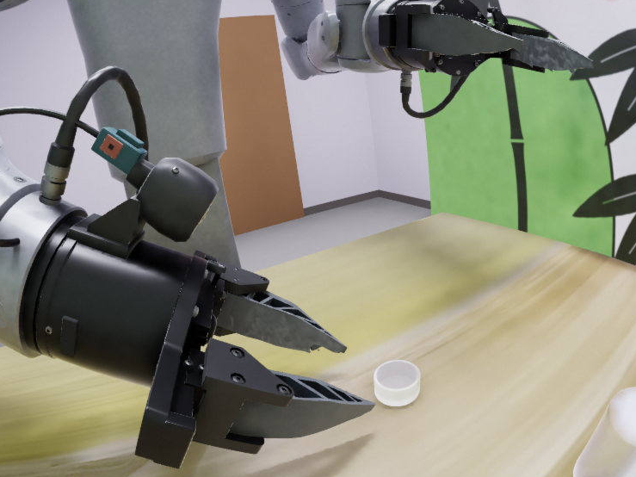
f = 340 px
Is distance camera to the spot at pixel (378, 58) smaller than 23 cm?
a. Yes b. No
Answer: b.
Estimate, in the real 3D scene, the distance from the spot at pixel (211, 417) to the spot at pixel (120, 253).
a. 7 cm b. 4 cm
Answer: a.
what is distance between the spot at pixel (188, 442) and the spot at pixel (540, 155)
a. 41 cm b. 10 cm c. 20 cm
Answer: a.
From the camera, how far is the spot at pixel (508, 145)?
a. 21 cm b. 36 cm
Answer: b.
